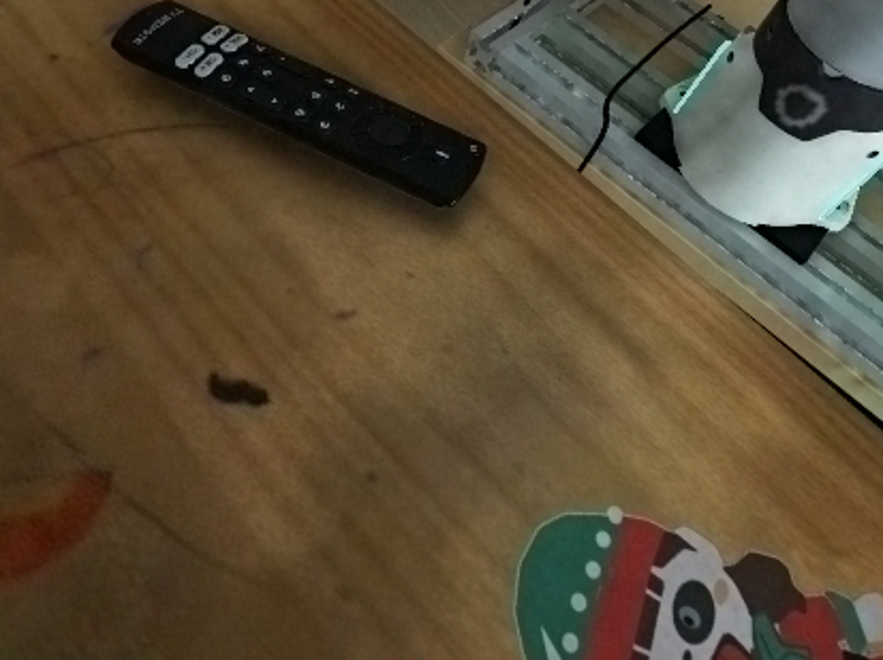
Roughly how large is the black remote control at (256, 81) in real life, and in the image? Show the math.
Actual span ≈ 15.8 cm
Edges: (125, 21), (474, 182)
Span in pixels = √((474 − 125)² + (182 − 21)²) = 384 px
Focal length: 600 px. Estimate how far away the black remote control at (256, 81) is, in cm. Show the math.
Depth = focal length × actual span ÷ span in pixels = 600 × 15.8 ÷ 384 = 24.7 cm
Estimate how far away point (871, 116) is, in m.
0.394
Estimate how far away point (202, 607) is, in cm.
16.8
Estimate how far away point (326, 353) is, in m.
0.209
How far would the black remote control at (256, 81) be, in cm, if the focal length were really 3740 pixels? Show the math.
Depth = focal length × actual span ÷ span in pixels = 3740 × 15.8 ÷ 384 = 153.9 cm
